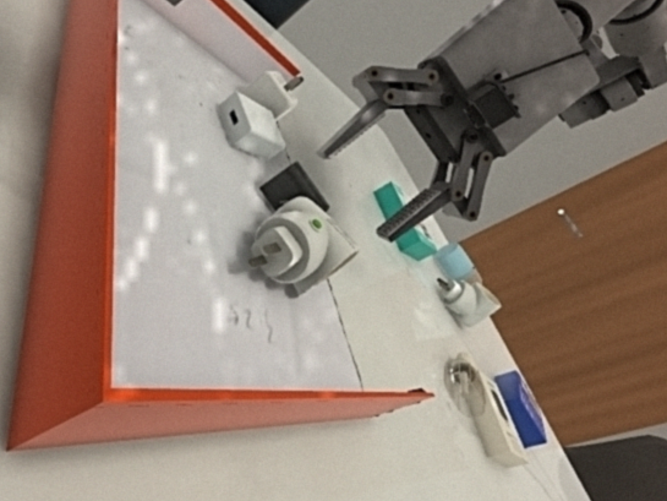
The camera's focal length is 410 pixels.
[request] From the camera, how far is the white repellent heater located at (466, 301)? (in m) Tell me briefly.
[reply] Approximately 0.595 meters.
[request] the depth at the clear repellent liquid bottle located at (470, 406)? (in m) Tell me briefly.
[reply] Roughly 0.439 meters from the viewpoint.
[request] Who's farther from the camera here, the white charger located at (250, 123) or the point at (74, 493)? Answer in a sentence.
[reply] I think the white charger located at (250, 123).
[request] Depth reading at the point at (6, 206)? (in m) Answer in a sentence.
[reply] I'd say 0.132 meters.
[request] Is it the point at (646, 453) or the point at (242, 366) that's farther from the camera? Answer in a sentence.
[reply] That would be the point at (646, 453).
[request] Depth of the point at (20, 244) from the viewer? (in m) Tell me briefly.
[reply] Close to 0.132 meters.
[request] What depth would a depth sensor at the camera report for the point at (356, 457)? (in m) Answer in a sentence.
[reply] That's 0.260 meters.
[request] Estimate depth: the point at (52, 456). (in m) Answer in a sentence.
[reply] It's roughly 0.120 meters from the lens.
